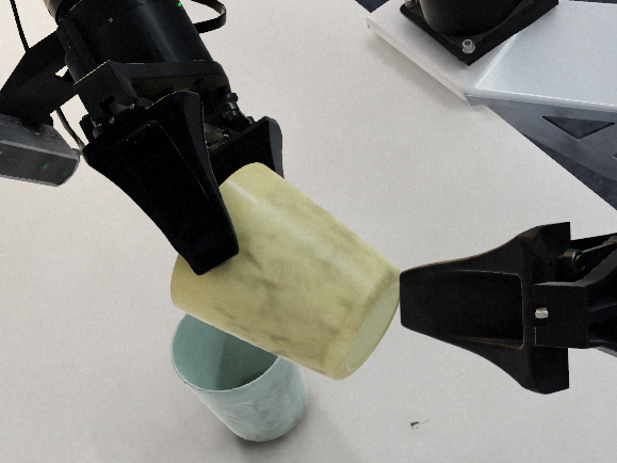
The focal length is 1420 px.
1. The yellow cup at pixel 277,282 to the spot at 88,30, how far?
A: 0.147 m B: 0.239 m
A
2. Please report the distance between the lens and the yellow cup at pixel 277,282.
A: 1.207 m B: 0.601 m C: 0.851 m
B
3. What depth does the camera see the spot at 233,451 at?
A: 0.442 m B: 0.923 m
B
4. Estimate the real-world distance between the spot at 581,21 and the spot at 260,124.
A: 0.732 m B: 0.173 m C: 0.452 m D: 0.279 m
C
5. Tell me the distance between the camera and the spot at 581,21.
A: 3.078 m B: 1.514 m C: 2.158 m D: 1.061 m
D
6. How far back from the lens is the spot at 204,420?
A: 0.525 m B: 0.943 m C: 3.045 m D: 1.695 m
B
